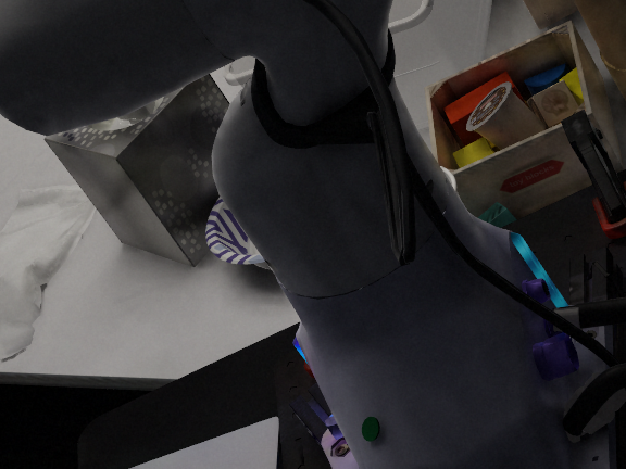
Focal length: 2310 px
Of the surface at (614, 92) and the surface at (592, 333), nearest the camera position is the surface at (592, 333).
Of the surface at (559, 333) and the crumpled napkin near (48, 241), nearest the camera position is the surface at (559, 333).
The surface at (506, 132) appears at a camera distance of 5.9 ft.
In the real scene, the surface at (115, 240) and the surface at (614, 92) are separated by 1.6 ft, point to point.
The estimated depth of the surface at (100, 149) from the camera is 6.3 ft.
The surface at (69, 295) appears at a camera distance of 6.6 ft.
